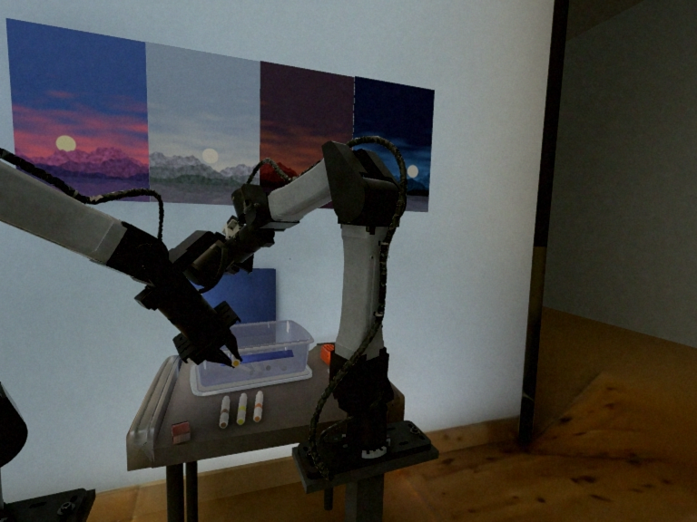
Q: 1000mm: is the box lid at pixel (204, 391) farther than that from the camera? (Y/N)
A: N
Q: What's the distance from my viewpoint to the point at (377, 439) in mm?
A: roughly 506mm
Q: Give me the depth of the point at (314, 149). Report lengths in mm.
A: roughly 1022mm
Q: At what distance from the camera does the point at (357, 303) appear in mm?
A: roughly 498mm
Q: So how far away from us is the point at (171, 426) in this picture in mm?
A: roughly 611mm
